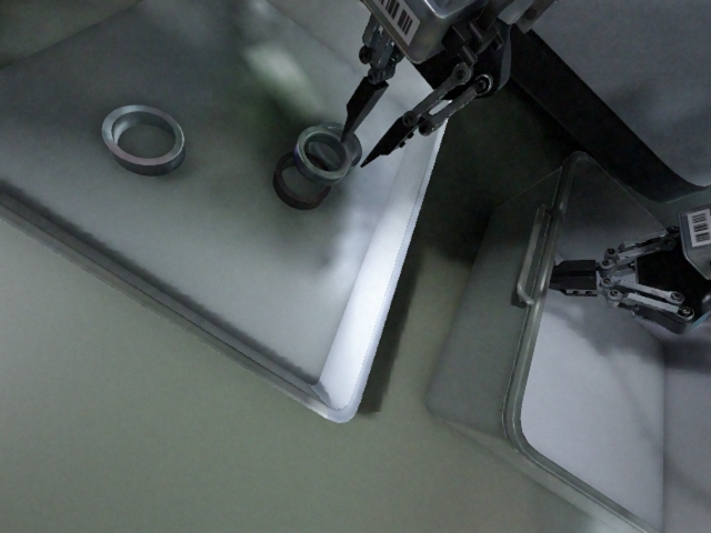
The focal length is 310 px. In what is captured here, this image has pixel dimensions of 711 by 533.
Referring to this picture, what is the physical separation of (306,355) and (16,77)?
29.9 cm

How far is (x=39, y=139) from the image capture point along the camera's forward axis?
0.726 ft

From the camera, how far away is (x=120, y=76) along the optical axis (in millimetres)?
256

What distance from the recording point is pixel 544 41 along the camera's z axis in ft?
1.218

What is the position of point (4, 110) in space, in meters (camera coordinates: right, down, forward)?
(-0.247, -0.110, 0.218)

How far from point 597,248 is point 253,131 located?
0.436 meters

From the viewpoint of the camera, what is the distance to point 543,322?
38.4cm

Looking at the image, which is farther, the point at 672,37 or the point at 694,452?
the point at 694,452

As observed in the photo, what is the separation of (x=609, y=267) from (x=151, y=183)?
40.7 cm

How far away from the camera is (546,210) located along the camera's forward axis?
10.86 inches

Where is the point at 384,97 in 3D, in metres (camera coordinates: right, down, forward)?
(0.036, -0.207, 0.377)

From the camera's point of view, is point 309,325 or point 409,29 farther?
point 309,325

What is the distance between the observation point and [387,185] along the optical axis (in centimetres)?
34.0

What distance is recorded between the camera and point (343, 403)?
20.9 cm

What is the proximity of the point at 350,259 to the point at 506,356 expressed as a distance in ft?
0.506

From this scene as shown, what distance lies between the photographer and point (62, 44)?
0.802 feet

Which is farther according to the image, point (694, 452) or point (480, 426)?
point (694, 452)
